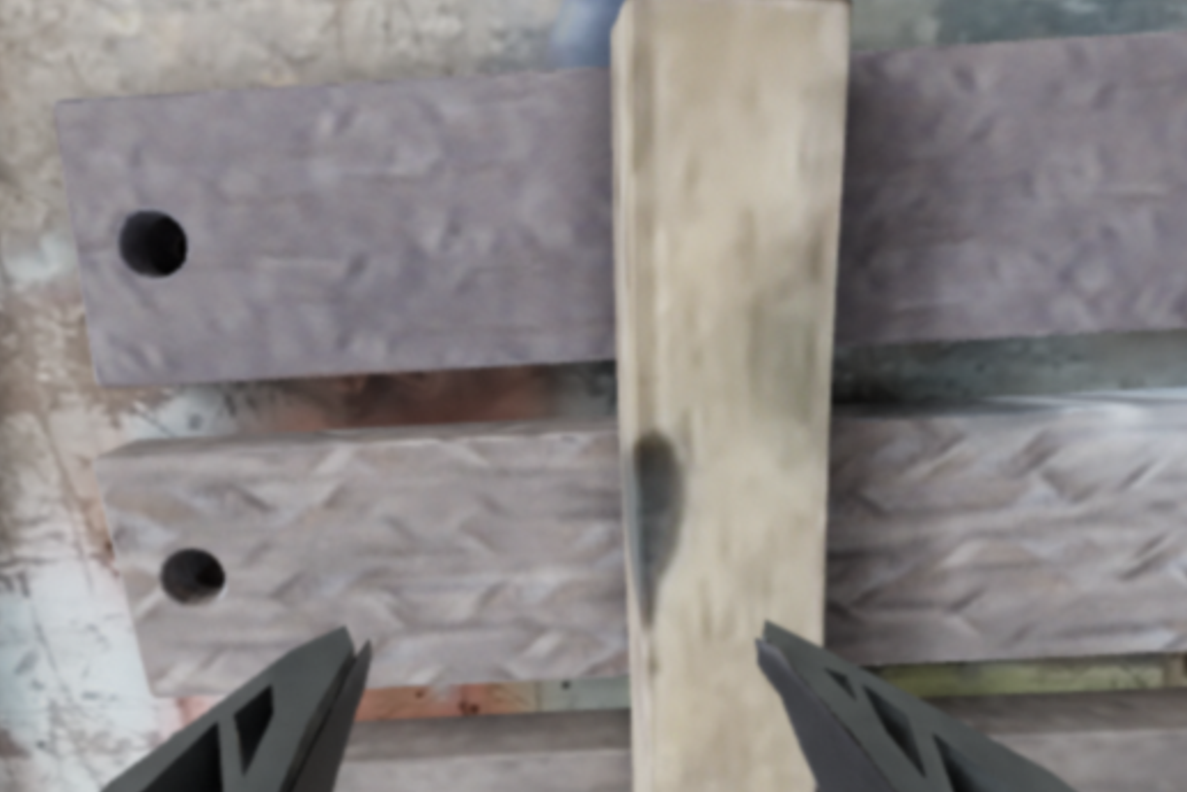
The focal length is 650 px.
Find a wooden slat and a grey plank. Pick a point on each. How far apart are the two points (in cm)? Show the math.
Wooden slat: at (722, 522), depth ≈ 14.7 cm
Grey plank: at (260, 526), depth ≈ 17.0 cm
Difference across the image ≈ 11.4 cm
Depth difference = 17.0 - 14.7 = 2.3 cm
Total distance = sqrt(difference across the image^2 + depth difference^2) = sqrt(11.4^2 + 2.3^2) = 11.6 cm
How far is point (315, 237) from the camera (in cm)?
15.8
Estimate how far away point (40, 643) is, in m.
0.197
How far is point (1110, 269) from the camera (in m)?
0.159
